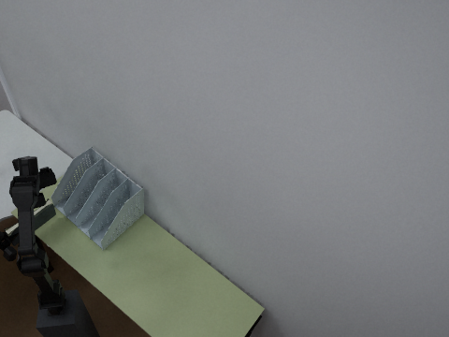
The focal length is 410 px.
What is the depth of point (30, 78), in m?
1.842
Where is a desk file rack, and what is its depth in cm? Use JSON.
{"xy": [109, 206], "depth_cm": 183.8}
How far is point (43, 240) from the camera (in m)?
1.842
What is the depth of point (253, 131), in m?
1.150
